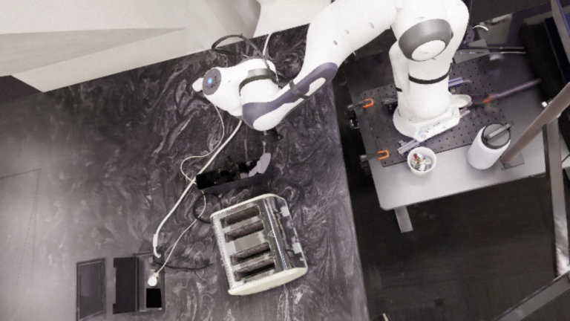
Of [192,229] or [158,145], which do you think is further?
[158,145]

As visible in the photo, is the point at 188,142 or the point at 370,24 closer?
the point at 370,24

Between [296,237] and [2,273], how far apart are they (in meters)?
1.271

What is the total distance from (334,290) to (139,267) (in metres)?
0.747

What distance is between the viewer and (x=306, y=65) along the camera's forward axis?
0.890m

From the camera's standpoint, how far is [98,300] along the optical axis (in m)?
1.573

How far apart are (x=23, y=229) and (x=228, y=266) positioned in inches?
40.29

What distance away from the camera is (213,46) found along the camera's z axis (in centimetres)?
105.2

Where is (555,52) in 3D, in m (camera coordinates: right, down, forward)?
(0.889, -0.355, 1.362)

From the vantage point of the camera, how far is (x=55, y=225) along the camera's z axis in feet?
5.609

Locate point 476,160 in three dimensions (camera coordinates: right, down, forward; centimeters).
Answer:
(62.9, -0.1, 135.7)

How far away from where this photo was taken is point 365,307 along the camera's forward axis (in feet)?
4.365

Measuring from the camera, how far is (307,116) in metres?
1.548

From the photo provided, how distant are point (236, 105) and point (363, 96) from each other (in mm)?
698

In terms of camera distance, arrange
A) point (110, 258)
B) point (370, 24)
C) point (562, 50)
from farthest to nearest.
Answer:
point (110, 258)
point (562, 50)
point (370, 24)

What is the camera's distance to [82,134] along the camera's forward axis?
5.882 feet

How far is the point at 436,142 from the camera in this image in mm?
1477
